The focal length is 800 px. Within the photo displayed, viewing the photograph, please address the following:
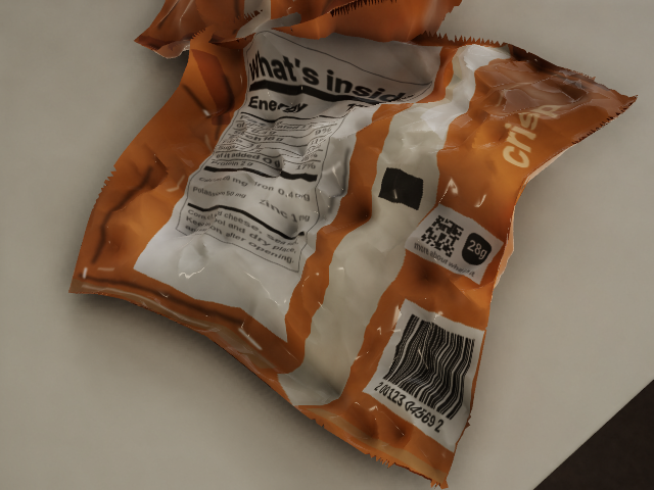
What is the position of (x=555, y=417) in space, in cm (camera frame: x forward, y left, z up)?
(24.4, -7.0, -5.3)

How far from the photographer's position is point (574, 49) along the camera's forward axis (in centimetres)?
30.2

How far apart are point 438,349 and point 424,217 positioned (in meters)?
0.038

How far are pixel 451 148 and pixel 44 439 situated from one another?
150mm

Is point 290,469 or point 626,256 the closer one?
point 290,469

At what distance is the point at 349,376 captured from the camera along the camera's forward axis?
0.766ft

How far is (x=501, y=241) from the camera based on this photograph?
0.745 feet

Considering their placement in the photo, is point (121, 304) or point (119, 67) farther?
point (119, 67)

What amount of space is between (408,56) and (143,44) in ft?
0.311

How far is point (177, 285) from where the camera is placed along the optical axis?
9.53 inches

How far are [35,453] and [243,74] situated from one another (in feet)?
0.461

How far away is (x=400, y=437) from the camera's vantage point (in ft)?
0.724

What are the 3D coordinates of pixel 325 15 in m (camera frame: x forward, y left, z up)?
(0.254, 0.000, 0.073)

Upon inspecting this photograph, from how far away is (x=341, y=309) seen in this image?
0.755 feet

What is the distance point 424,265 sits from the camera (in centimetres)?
22.9

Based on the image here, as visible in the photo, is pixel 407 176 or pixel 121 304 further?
pixel 121 304

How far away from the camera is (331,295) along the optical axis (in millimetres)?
231
